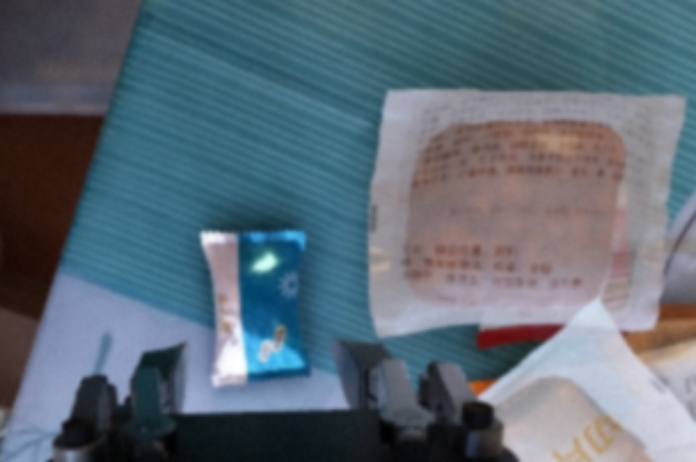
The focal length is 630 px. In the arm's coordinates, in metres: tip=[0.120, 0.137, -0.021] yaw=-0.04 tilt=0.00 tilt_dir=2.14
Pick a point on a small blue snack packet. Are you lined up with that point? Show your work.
Small blue snack packet: at (255, 323)
Spot straight below the gripper: (257, 322)
Gap right in the picture ≈ -0.001 m
Gap up in the picture ≈ -0.001 m
Picture right, in the arm's axes = (cos(yaw), sin(yaw)) = (cos(-0.04), sin(-0.04)) = (0.999, -0.040)
Picture up, in the arm's axes = (-sin(yaw), cos(yaw)) = (0.040, 0.999)
Move = gap right × picture right + gap up × picture up = -0.001 × (0.999, -0.040) + (-0.001) × (0.040, 0.999) = (-0.001, -0.001) m
New position = tip + move = (0.120, 0.137) + (-0.001, -0.001) = (0.119, 0.136) m
Distance to move = √((-0.001)² + (-0.001)²) = 0.001 m
Lined up (within 0.02 m)? 0.001 < 0.02, so yes
